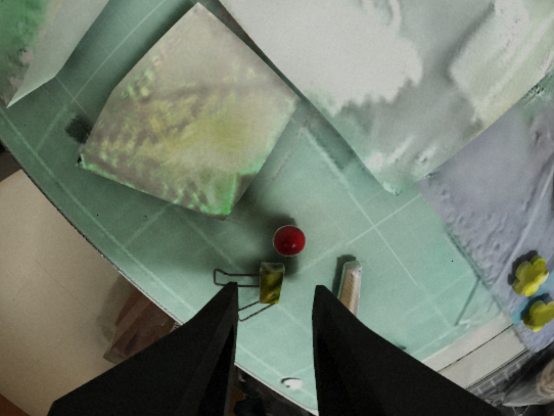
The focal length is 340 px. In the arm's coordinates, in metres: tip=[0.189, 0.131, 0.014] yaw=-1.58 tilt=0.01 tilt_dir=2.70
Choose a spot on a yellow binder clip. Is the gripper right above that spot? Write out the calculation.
Yellow binder clip: pixel (270, 276)
Spot straight below the gripper: (276, 285)
Gap right in the picture ≈ -0.002 m
Gap up in the picture ≈ 0.004 m
Picture right, in the arm's axes = (cos(yaw), sin(yaw)) = (cos(-1.58), sin(-1.58)) = (-0.009, -1.000)
Picture up, in the arm's axes = (-sin(yaw), cos(yaw)) = (1.000, -0.009)
Move = gap right × picture right + gap up × picture up = -0.002 × (-0.009, -1.000) + 0.004 × (1.000, -0.009) = (0.004, 0.002) m
Goal = tip + move = (0.189, 0.131) + (0.004, 0.002) = (0.193, 0.133) m
Distance to move = √(0.004² + 0.002²) = 0.004 m
Lined up (within 0.02 m)? 0.004 < 0.02, so yes
